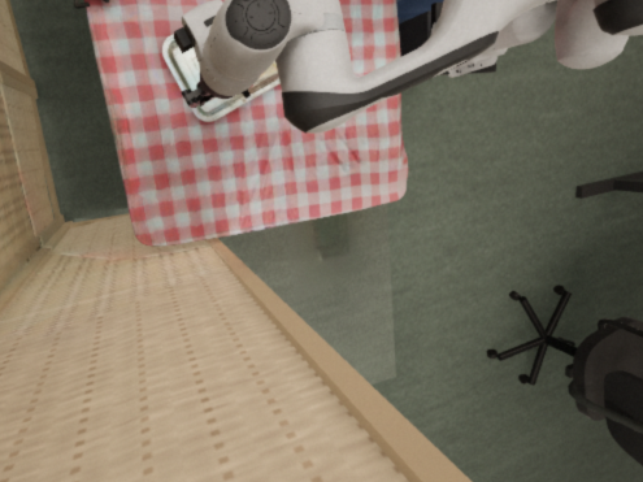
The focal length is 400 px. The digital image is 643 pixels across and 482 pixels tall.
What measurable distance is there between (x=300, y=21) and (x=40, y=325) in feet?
1.976

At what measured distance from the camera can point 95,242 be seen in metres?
1.047

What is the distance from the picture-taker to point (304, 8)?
449 millimetres

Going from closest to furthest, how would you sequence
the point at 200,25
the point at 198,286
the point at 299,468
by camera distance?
the point at 299,468, the point at 200,25, the point at 198,286

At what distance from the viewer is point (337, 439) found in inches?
14.00

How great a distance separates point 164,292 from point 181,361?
0.774 ft

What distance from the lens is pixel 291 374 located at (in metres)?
0.445

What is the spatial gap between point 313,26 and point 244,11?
0.303ft

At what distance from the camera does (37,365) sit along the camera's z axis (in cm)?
48.4

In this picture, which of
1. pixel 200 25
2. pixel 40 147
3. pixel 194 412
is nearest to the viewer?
pixel 194 412

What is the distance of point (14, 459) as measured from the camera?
0.338m

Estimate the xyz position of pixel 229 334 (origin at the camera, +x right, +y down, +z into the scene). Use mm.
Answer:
(-130, 126, 534)

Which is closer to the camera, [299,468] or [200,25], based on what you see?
[299,468]

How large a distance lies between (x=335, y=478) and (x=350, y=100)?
397 mm

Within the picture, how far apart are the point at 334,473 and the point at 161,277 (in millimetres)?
547

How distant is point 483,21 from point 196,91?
0.410m

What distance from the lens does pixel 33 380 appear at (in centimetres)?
45.4

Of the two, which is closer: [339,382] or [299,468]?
[299,468]

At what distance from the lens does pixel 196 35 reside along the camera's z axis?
0.516 meters

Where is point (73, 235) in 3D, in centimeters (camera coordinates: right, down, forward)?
(-81.2, -1.8, 117.7)

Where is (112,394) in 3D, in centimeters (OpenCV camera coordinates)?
(-23.8, 17.2, 42.2)

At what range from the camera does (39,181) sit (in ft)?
3.803
